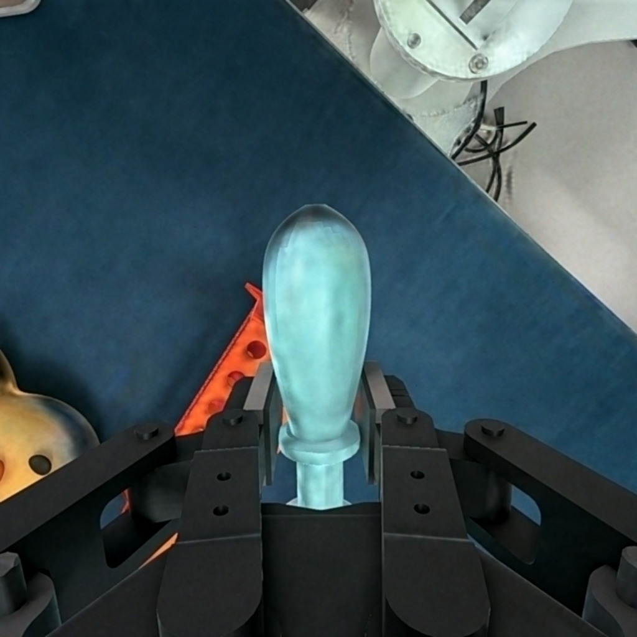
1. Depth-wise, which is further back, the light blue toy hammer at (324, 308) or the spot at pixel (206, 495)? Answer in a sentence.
The light blue toy hammer at (324, 308) is further.
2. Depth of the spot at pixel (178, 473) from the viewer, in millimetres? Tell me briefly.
105 mm or so.
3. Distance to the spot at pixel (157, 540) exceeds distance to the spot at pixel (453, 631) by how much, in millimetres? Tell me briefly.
Looks like 53 mm.
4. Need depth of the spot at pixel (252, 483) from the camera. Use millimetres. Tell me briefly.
Depth: 81 mm.
